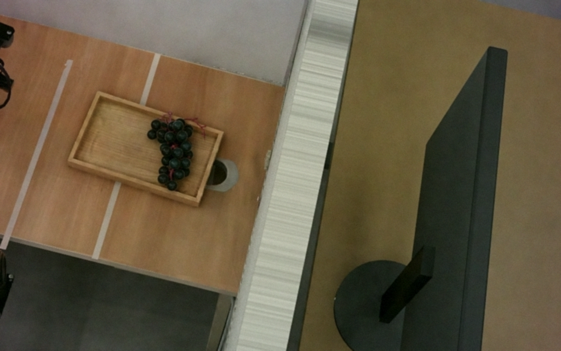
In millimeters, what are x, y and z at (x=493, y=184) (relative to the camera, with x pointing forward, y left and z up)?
(1338, -306, -13)

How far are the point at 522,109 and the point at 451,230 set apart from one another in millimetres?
650

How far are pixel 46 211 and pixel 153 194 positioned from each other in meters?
0.198

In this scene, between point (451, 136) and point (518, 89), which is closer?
point (451, 136)

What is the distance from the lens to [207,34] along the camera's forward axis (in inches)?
70.39

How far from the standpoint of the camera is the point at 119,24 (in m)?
1.819

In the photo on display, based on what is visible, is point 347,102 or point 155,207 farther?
point 347,102

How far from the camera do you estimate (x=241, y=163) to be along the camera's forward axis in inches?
71.49

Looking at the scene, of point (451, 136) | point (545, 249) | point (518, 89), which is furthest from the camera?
point (518, 89)

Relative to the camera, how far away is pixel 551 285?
1.812 m

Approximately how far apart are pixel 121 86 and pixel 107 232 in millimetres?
306

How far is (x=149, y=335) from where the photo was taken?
240.2cm

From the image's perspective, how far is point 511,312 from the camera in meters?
1.778

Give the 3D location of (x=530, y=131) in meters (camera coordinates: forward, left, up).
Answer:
(1.946, -0.520, 0.092)

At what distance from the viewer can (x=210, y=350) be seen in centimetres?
231.2

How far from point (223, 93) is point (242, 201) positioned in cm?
23.4

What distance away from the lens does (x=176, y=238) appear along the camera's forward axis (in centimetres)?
173.6
